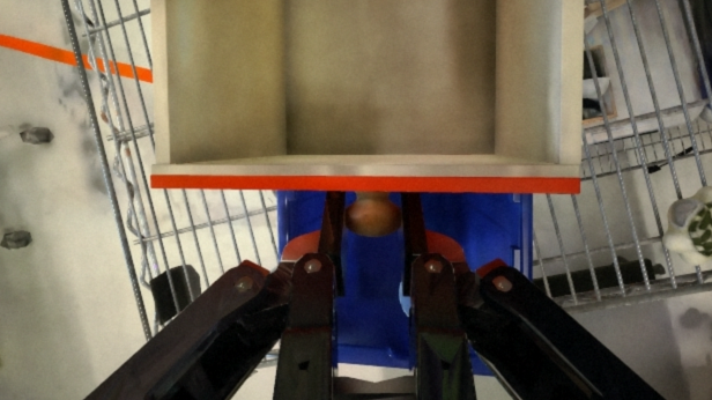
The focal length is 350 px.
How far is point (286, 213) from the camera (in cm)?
20.2
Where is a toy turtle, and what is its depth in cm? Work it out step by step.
Pixel: (707, 214)
Edges: (703, 186), (706, 262)
Apparent size = √((706 - 703)² + (262 - 186)²) = 76 px
Real size ≈ 5.9 cm
Distance from the camera = focal length × real size / apparent size = 350 × 5.9 / 76 = 27.2 cm
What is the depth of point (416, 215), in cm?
12.5
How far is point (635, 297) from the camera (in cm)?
29.9
